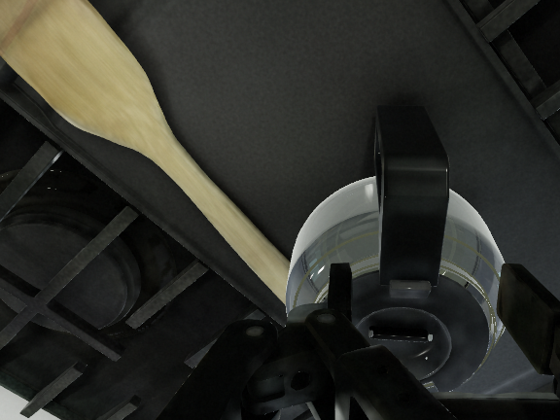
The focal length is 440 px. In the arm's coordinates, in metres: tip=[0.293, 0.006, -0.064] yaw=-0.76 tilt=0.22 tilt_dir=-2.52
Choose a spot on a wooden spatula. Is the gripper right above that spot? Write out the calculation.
Wooden spatula: at (33, 41)
Spot straight below the gripper: (413, 245)
Gap right in the image ≈ -0.200 m
Gap up in the image ≈ 0.069 m
Image right, in the arm's axes = (cos(yaw), sin(yaw)) = (cos(-0.76), sin(-0.76)) = (0.725, -0.689)
Image up, in the arm's axes = (-sin(yaw), cos(yaw)) = (0.689, 0.725)
Move = gap right * image right + gap up * image up = -0.200 * (0.725, -0.689) + 0.069 * (0.689, 0.725) = (-0.097, 0.188) m
Goal = tip + move = (0.293, 0.006) + (-0.097, 0.188) = (0.196, 0.194) m
Distance to move = sqrt((-0.097)^2 + 0.188^2) = 0.212 m
Lined up (within 0.02 m)? 0.212 >= 0.02, so no
